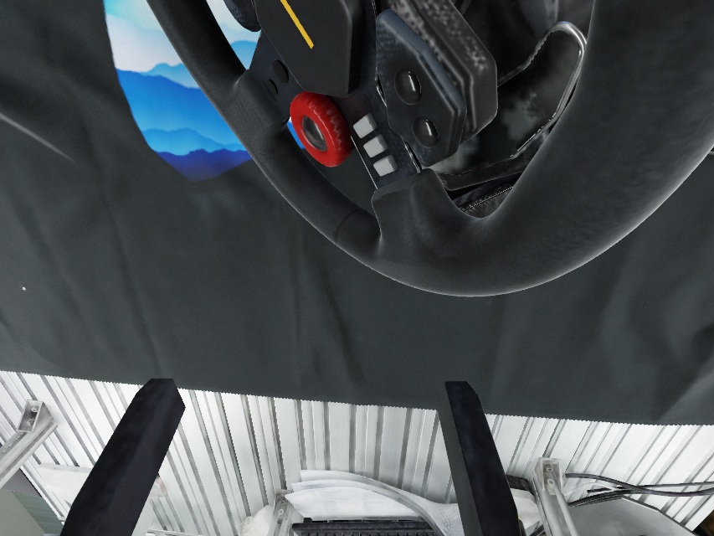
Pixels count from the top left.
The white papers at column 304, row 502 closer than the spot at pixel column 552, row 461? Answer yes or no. No
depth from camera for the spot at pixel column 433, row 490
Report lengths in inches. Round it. Roughly 23 in.
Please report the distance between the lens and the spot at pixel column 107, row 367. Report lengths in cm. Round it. That's 50 cm.
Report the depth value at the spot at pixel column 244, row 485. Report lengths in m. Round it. Roughly 0.62 m from the viewpoint.
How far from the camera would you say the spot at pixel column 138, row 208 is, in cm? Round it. Roughly 37 cm from the viewpoint.
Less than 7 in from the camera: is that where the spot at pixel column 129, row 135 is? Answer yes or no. No
